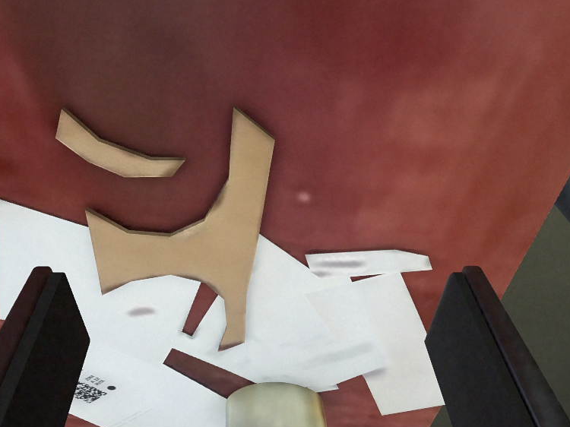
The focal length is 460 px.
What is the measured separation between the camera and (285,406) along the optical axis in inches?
15.42

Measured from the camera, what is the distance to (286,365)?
39.0cm

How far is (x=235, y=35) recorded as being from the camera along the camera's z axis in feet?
0.676

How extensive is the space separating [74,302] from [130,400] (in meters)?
0.361

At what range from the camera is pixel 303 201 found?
0.276 m

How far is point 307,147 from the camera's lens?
250mm

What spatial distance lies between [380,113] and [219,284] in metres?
0.157

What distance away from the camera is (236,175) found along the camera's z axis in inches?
9.92

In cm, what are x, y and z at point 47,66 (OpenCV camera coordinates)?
(-11.7, -7.2, 21.0)

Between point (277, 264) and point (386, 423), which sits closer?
point (277, 264)

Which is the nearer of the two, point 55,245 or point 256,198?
point 256,198

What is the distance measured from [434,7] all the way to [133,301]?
0.877 ft

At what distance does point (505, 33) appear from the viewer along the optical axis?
21.4cm

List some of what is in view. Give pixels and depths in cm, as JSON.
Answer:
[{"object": "cut paper", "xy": [279, 327], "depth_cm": 35.6}, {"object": "tape roll", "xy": [281, 412], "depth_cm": 38.7}]

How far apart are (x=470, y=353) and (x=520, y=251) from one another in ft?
0.789

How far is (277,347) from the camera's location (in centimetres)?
37.3

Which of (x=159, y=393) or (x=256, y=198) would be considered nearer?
(x=256, y=198)

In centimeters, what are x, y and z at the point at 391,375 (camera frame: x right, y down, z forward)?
(8.7, 13.5, 40.6)
